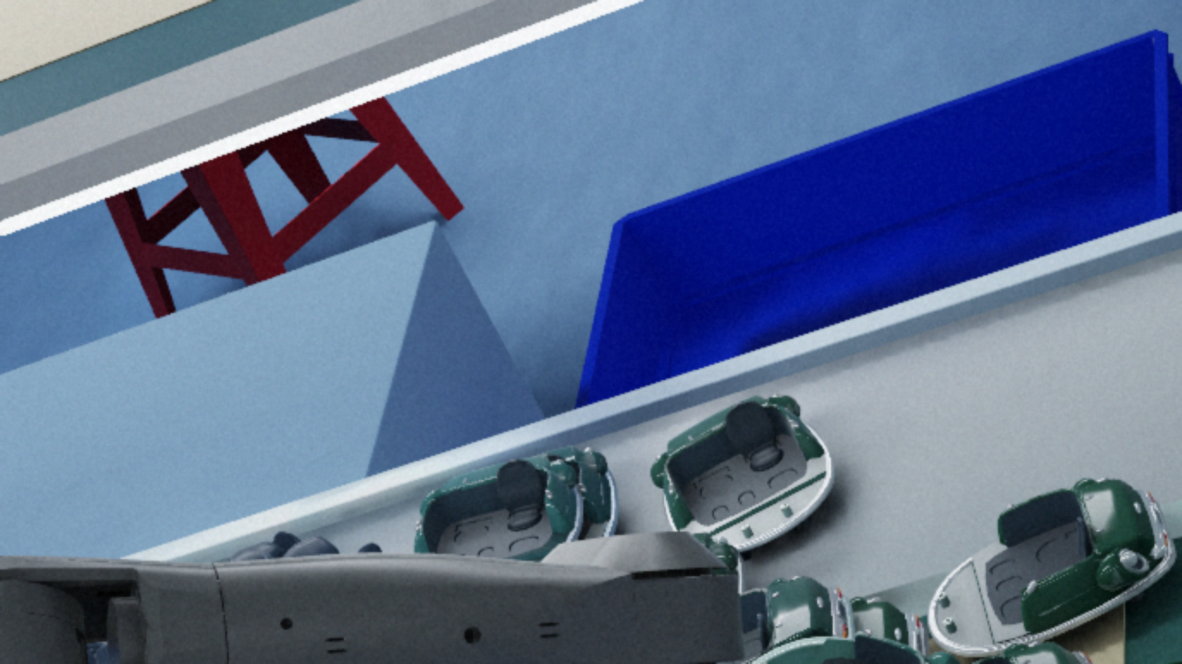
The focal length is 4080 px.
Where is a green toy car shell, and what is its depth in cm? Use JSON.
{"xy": [1074, 534], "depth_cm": 309.6}
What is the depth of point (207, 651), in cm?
244.7
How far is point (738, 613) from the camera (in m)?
2.602
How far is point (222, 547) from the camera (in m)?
3.772
